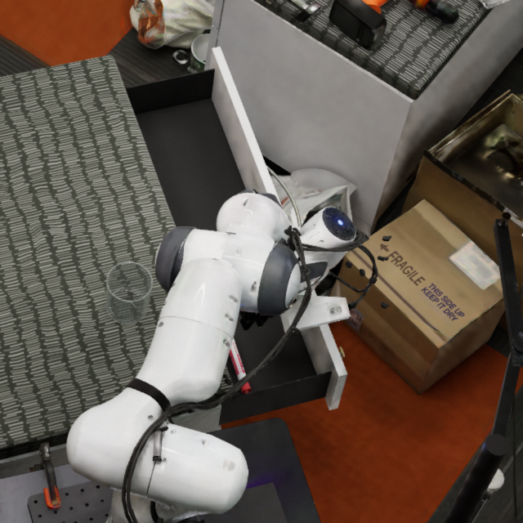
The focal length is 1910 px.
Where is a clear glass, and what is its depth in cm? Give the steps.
Location: (127, 281)
Edges: (129, 261), (129, 324)
Size in pixels = 324 - 261 = 63 px
Physical size: about 11.5 cm
Depth = focal length * physical size / size in pixels = 1910 * 11.5 / 63 = 348.7 cm
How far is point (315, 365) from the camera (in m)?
3.596
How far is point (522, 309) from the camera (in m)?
4.079
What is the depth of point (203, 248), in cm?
279.9
